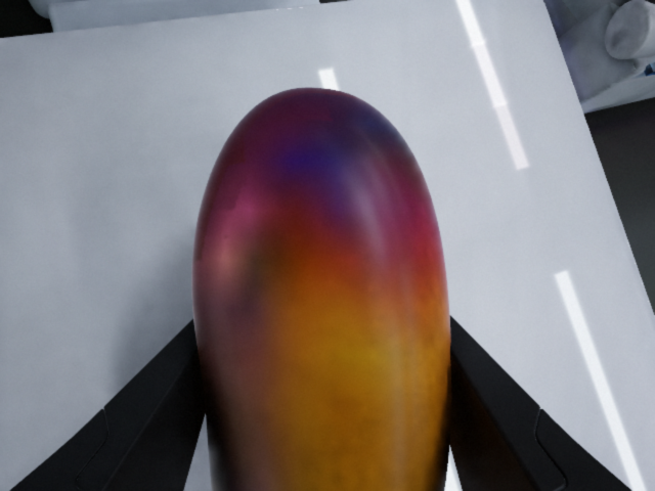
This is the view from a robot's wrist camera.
### 5.4 cm — is the mango at (x=359, y=226) closer than that to the camera?
No.

### Of point (x=438, y=287) and point (x=514, y=449), which lies nearer to the camera? Reply in plain English.
Pretty sure it's point (x=514, y=449).

### is point (x=304, y=224) further away than 4 cm from cam
Yes.

### Which is closest to the camera between point (x=485, y=253) and point (x=359, y=378)? Reply in plain English.
Going with point (x=359, y=378).

### Say how far the mango at (x=359, y=226) is from point (x=514, y=449). Reply in plain English.
Somewhere around 4.8 cm.

### What distance separates point (x=385, y=11) from the camera? Reply in plain English.
About 21.7 cm.

### Does the gap between the lens and point (x=183, y=410) exceed 20 cm?
No.

### I need the actual distance from point (x=304, y=224) to point (x=359, y=378), not the on-screen one. Reply in plain English.
I'd say 3.2 cm.

